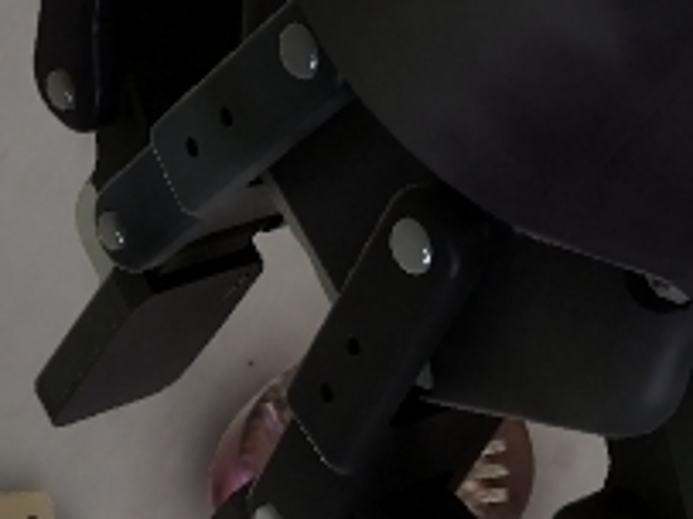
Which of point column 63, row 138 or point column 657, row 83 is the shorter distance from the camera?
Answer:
Point column 657, row 83.
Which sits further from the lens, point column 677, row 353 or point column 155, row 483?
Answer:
Point column 155, row 483.
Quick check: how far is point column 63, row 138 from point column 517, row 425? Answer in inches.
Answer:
5 inches.
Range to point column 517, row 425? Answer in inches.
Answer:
20 inches.
